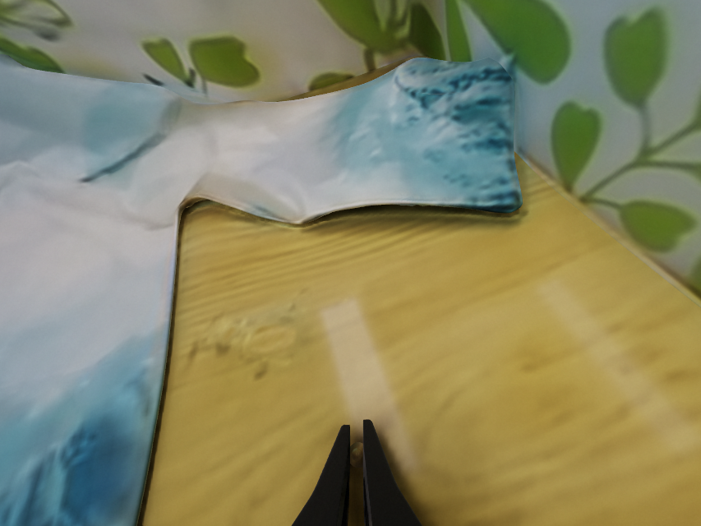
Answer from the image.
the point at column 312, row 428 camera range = 117mm
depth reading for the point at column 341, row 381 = 126mm
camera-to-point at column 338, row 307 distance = 147mm
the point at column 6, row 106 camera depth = 213mm
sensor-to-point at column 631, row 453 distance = 95mm
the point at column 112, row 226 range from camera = 208mm
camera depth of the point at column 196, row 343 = 149mm
